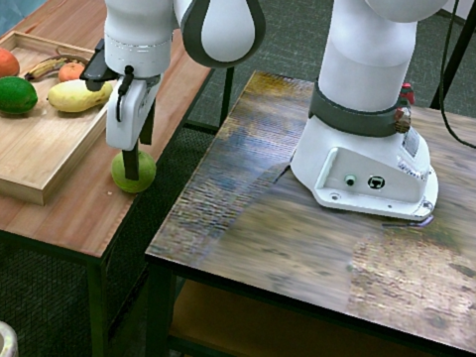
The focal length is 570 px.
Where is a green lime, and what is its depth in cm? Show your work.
Location: (10, 89)
Endpoints: (12, 76), (12, 114)
Size in pixels = 114 - 76 = 38 px
True size ≈ 6.5 cm
Distance from the camera = focal length * true size / size in pixels = 570 * 6.5 / 38 = 97.5 cm
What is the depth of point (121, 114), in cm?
72.2
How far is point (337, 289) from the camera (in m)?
0.707
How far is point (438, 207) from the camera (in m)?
0.845
